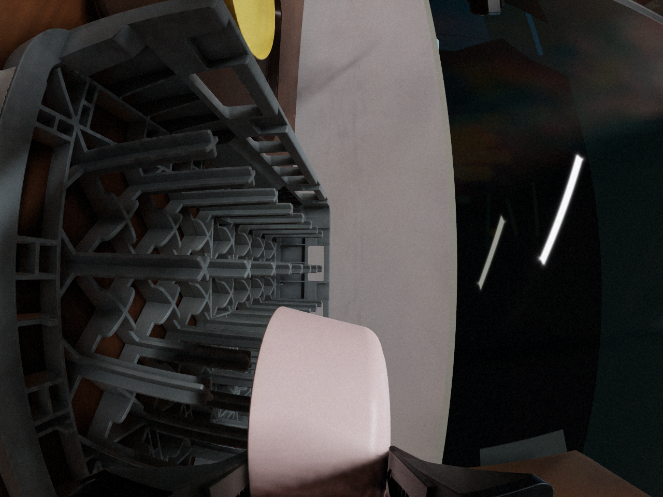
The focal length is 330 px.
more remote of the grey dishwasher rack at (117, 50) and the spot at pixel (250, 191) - the spot at pixel (250, 191)
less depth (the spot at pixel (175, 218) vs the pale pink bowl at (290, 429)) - the pale pink bowl at (290, 429)
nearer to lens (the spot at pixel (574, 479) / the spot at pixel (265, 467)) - the spot at pixel (265, 467)
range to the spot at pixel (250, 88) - 16.9 cm
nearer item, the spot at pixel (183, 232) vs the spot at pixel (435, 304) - the spot at pixel (183, 232)
